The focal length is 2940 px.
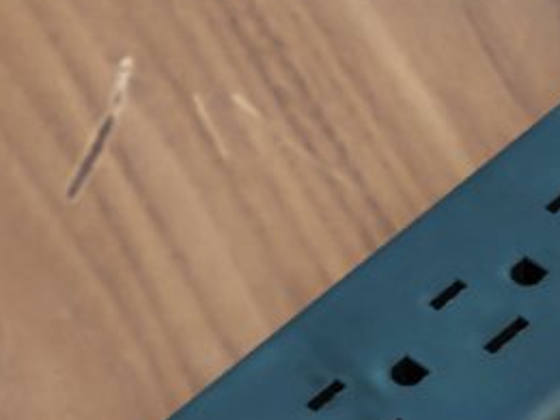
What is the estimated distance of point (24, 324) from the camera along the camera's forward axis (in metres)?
0.524

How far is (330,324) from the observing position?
47.5 cm

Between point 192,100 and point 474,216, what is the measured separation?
89mm

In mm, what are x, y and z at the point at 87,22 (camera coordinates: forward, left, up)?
(576, 38, 37)

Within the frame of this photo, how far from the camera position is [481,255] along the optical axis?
1.586ft

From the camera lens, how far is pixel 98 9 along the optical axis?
22.78 inches

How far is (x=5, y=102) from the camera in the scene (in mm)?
562

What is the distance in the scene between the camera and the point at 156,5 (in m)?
0.579

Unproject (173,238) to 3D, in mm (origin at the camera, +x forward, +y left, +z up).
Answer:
(536, 19, -5)

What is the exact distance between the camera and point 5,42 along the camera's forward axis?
574 millimetres

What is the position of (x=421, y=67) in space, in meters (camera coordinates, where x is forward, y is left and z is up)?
(0.563, -0.027, 0.027)

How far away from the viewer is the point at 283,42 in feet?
1.868

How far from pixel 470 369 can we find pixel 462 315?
11mm

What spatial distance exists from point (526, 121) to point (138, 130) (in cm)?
7.3

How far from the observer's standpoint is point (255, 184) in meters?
0.544
